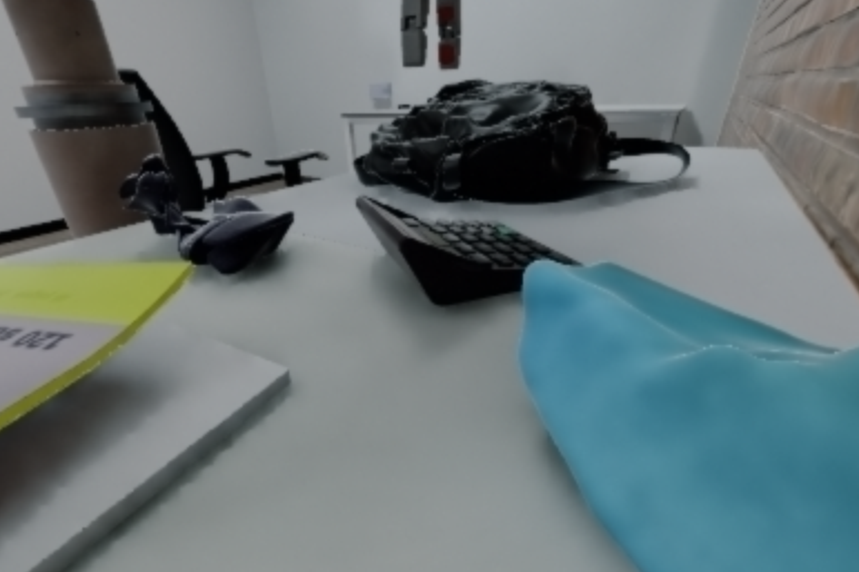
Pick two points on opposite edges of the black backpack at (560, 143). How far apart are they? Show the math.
Physical span: about 45.8 cm
Edges: (369, 137), (685, 147)
Span in the image = sqrt((685 - 369)^2 + (147 - 137)^2) = 316 px
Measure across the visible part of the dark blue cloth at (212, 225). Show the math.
Physical span: about 14.7 cm
Edges: (120, 186), (273, 251)
Span in the image = sqrt((273 - 120)^2 + (251 - 186)^2) = 166 px
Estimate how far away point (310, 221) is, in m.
0.440
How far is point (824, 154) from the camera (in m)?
0.417
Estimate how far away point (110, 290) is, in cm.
18.4
